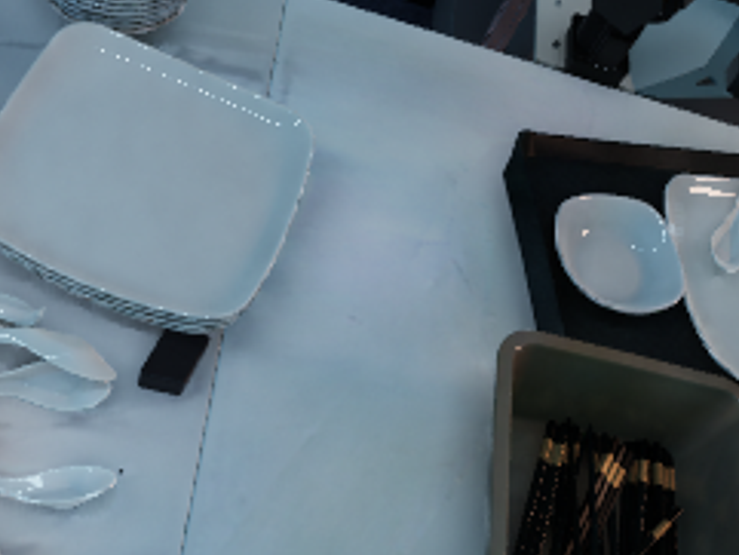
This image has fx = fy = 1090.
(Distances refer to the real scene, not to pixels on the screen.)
1. distance the spot at <243, 44> and the spot at <716, 167>
0.496 m
2. At what distance from the camera does the white spoon at <734, 259> appear?
1.069 m
3. Is the spot at <366, 351> more in the foreground than the spot at <243, 44>? (Y/N)
Y
4. What depth would a depth sensor at the camera report for the spot at <666, 274>?
1.020 m
5. Is the spot at <716, 167> in excess of 3 m from the lens? (Y/N)
N
6. what depth is the spot at <547, 225> at
1.036 m
